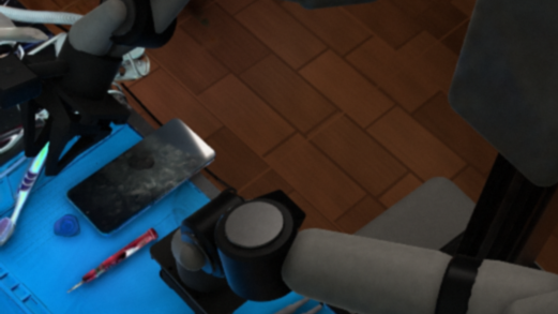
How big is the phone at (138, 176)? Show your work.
Real span ≈ 16.1 cm
Edge pixels: (84, 216), (197, 134)
Span in pixels = √((197 - 84)² + (216 - 134)²) = 140 px
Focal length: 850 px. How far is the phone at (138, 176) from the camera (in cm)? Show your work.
Depth = focal length · real span / span in pixels = 850 · 16.1 / 140 = 97.8 cm
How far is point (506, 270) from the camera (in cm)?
59.5
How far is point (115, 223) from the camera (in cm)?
92.9
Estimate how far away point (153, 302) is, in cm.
89.8
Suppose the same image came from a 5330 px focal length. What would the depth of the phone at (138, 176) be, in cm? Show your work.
Depth = focal length · real span / span in pixels = 5330 · 16.1 / 140 = 613.0 cm
